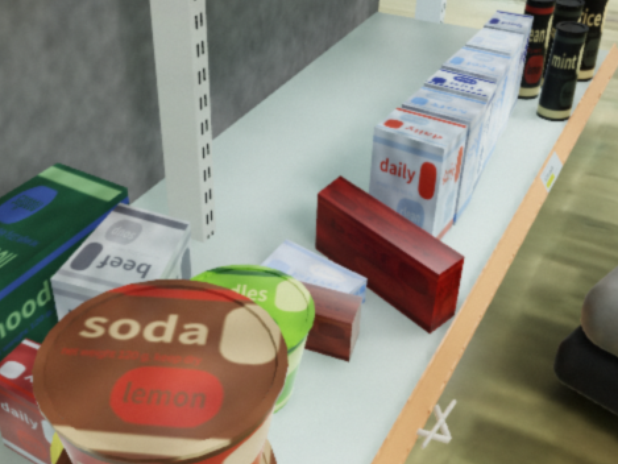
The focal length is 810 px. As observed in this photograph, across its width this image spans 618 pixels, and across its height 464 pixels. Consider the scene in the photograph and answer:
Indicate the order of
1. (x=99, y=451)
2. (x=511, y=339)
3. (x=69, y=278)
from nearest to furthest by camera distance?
(x=99, y=451) < (x=69, y=278) < (x=511, y=339)

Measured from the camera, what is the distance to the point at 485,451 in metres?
0.99

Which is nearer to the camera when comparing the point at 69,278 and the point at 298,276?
the point at 69,278

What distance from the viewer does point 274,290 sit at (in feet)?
2.70

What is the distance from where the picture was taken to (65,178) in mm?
892

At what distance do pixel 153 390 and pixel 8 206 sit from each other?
0.49 m

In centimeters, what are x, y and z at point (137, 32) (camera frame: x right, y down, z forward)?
(-22.4, -26.1, 103.9)

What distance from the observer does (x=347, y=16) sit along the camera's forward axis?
165.0cm

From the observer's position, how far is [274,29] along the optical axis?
1383 millimetres

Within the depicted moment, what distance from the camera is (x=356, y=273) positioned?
0.96 metres

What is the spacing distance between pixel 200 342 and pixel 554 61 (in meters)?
1.03

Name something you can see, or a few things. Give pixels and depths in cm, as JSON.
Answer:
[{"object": "red noodle bowl", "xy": [198, 365], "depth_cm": 44.8}, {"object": "dark red box", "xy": [376, 251], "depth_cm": 95.6}, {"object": "dark bottle", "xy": [551, 102], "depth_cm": 135.6}]

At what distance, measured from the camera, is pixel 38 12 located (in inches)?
34.19

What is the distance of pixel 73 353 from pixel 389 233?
1.787ft

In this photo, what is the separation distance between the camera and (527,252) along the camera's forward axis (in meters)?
1.32

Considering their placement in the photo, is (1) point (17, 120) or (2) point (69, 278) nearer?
(2) point (69, 278)

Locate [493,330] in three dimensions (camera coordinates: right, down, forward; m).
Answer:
(0.257, 0.138, 1.168)

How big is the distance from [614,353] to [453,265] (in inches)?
8.79
